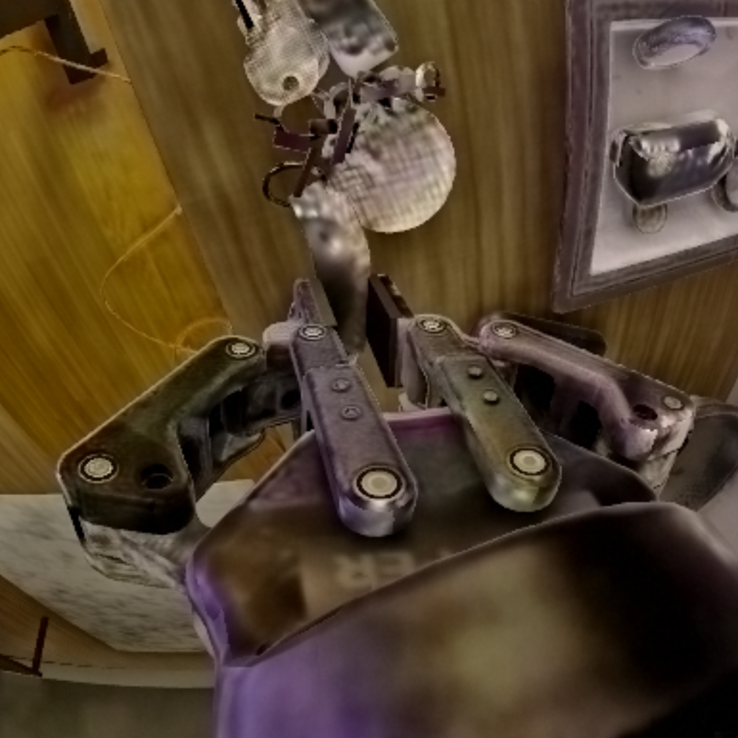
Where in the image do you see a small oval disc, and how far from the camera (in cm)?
[668,52], 15.0 cm

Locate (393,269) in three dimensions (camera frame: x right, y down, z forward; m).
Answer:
(0.011, -0.042, 0.224)

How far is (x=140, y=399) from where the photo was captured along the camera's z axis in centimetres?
9.8

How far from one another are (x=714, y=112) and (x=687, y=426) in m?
0.176

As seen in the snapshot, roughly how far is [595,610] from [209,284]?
114.0cm

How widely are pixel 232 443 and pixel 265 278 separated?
107 millimetres

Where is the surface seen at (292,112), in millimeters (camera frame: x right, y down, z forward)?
(-25, -89, 166)

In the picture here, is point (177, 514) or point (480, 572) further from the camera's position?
point (177, 514)

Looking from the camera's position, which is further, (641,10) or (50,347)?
(50,347)

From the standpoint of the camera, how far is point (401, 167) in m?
0.151

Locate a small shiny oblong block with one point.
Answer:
(643,169)

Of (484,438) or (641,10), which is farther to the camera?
(641,10)

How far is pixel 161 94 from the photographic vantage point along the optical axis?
151 millimetres

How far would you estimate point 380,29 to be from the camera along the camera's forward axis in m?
0.116

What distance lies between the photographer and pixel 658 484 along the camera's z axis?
0.111 m

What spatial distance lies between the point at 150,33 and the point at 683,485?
1.729 feet

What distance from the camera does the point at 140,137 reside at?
830mm

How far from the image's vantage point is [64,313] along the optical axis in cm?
108.4

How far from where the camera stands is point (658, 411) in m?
0.103
